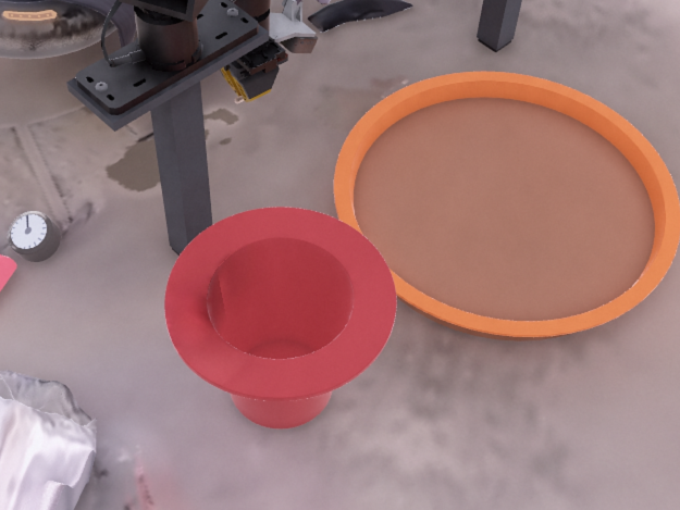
### Need depth of the orange round basin @ (454, 219) from the camera. Roughly is fine.
1.4 m

### Need depth of the red bucket @ (264, 341) from the camera. Roughly is fine.
1.3 m

### Need depth of the spot at (425, 280) from the camera. Roughly is fine.
1.3 m

### Need depth of the pink tyre inflator @ (29, 229) from the camera. Roughly is fine.
1.3 m

### Need depth of the spot at (59, 432) from the camera. Roughly is fine.
1.1 m

### Need depth of the spot at (464, 248) from the camera. Roughly is fine.
1.4 m

